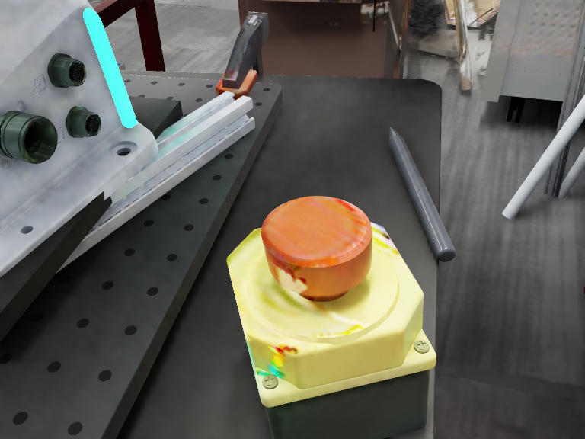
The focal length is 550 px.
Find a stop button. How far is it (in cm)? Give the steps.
Pixel: (330, 361)
Edges: (246, 342), (423, 297)
Size in the image = √((423 - 246)² + (342 - 297)²) = 183 px
Physical size ≈ 6.8 cm
Depth = focal length · physical size / size in the image = 550 · 6.8 / 183 = 20.4 cm
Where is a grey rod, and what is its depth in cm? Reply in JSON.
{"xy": [426, 216], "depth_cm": 33.3}
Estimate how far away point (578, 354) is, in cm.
113.9
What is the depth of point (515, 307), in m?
1.242
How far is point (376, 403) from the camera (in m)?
0.222
